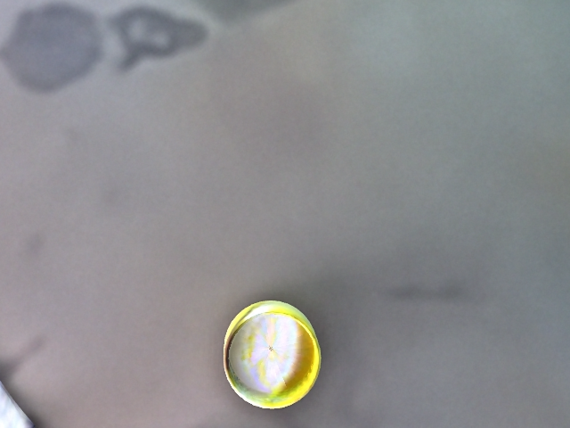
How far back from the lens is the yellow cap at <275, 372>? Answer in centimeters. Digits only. 17.7
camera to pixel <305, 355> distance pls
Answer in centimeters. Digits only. 17.9
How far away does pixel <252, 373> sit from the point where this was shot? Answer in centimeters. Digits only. 17.7
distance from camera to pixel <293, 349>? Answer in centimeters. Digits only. 17.9
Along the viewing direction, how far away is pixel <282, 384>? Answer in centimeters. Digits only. 17.7
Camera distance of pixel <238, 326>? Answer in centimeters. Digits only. 16.3
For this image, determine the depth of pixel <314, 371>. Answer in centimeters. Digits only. 16.4
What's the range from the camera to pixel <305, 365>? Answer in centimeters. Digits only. 17.8
